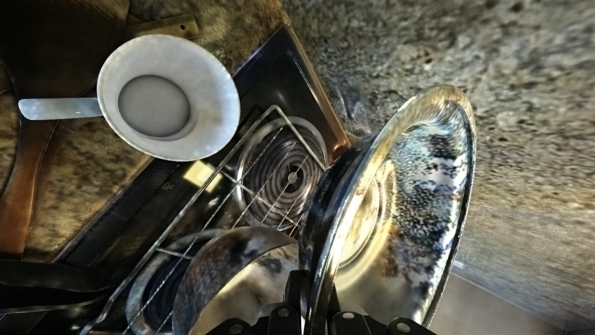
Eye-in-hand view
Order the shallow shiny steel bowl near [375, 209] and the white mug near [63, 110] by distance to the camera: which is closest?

white mug

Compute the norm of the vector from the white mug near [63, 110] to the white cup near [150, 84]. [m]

0.093

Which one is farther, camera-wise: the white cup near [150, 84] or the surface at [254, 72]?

surface at [254, 72]

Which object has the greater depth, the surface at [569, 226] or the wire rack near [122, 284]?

surface at [569, 226]

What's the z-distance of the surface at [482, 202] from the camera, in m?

0.433

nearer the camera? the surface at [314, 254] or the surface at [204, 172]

surface at [314, 254]

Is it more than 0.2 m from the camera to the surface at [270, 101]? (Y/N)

Y.

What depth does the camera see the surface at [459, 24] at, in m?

0.219

